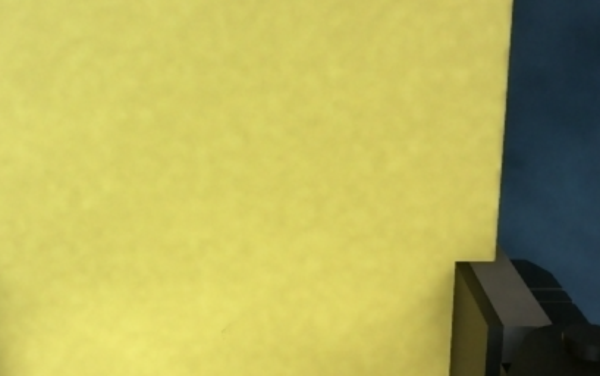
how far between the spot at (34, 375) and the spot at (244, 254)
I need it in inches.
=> 1.2
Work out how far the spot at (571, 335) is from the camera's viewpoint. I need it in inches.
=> 3.3
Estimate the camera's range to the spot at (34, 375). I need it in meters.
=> 0.113
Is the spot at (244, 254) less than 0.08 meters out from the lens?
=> No.
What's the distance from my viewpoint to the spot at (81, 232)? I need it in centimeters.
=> 10.8
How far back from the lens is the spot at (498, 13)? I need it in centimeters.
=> 10.2
